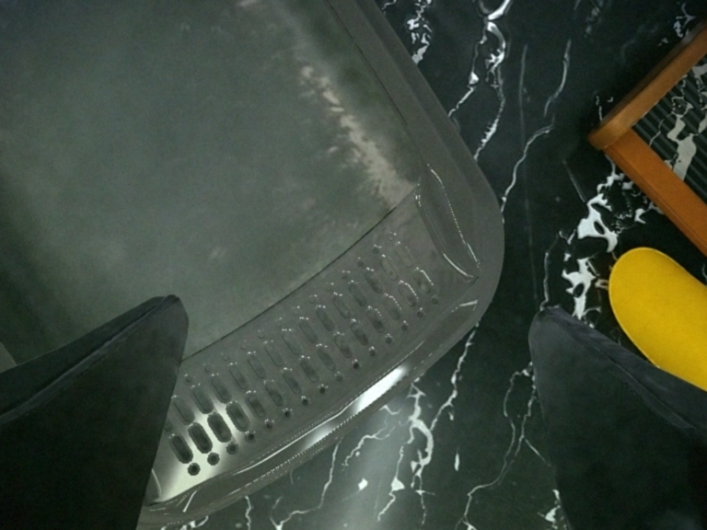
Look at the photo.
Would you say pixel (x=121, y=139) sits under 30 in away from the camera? Yes.
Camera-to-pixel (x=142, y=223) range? The depth of pixel (x=142, y=223) is 14.9 in.
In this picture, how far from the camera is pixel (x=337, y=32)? The distance between the lens and pixel (x=337, y=32) is 14.5 in.
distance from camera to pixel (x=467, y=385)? Relative to the camera, pixel (x=467, y=385) sits at a depth of 15.2 in.
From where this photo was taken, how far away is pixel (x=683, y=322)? Seen from the camera, pixel (x=683, y=322) lies at a depth of 14.3 in.
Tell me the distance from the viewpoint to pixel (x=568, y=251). The camera sees pixel (x=568, y=251) at a depth of 15.7 in.
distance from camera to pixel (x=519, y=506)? Pixel (x=519, y=506) appears at a camera distance of 15.1 in.
